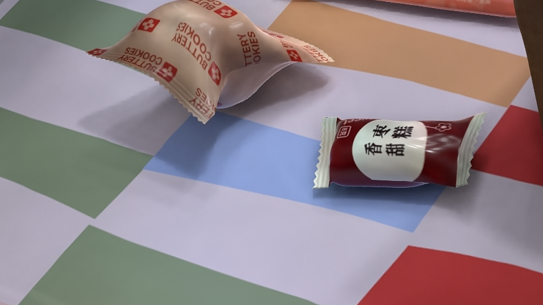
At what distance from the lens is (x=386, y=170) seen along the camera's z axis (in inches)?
28.19

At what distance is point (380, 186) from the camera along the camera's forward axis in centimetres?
72.4

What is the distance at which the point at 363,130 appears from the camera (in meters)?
0.723

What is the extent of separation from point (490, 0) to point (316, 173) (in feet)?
0.344

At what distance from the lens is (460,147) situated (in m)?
0.713

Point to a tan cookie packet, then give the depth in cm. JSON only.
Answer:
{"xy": [224, 74], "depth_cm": 74.9}

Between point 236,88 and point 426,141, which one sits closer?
point 426,141

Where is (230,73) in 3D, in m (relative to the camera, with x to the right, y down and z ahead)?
(-0.015, -0.029, 0.752)

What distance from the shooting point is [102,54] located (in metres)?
0.763

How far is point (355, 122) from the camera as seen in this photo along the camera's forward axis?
728mm

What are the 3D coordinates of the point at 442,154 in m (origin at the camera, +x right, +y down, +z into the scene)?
(0.059, 0.001, 0.710)

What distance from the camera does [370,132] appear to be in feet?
2.366

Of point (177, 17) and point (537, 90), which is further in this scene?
point (177, 17)

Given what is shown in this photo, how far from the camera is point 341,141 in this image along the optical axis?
72.3 cm

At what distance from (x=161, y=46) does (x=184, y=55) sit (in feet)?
0.037

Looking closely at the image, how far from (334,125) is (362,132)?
21 mm

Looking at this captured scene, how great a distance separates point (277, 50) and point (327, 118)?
35 millimetres

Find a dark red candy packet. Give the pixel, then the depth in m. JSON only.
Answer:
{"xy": [411, 152], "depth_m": 0.711}
